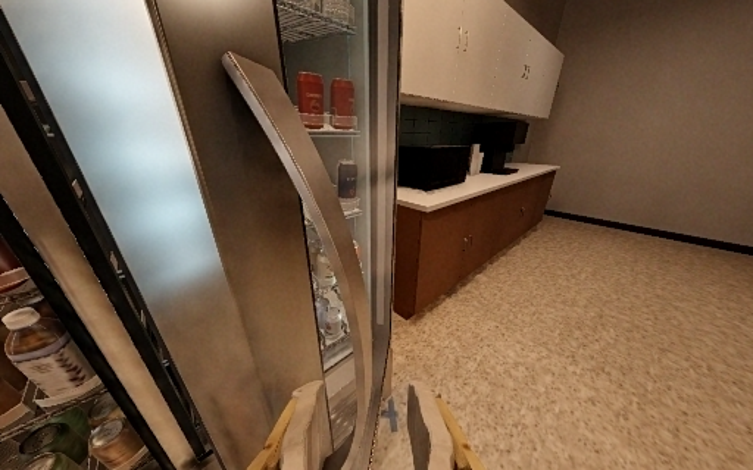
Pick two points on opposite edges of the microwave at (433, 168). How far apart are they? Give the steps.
True span: about 29.0 cm
Opposite edges: (433, 145), (433, 189)
Span in the image = 189 - 145 = 44 px
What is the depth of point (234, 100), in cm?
8.3
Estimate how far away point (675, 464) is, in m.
0.97
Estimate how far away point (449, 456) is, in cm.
8.1
